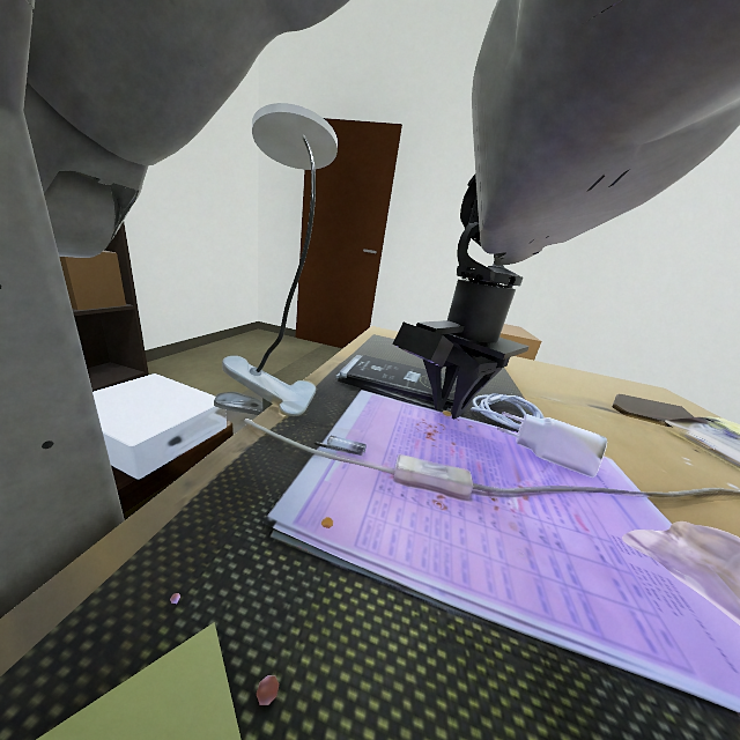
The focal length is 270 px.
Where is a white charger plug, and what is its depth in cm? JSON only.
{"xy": [546, 439], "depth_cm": 27.7}
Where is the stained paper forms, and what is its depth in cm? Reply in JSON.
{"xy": [624, 619], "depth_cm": 15.1}
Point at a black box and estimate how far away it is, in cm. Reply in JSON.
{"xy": [406, 376], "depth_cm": 39.7}
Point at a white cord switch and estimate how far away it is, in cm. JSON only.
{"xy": [454, 475], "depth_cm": 21.9}
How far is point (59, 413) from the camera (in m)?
0.13
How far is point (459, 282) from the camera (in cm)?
27.2
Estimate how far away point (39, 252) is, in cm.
11.5
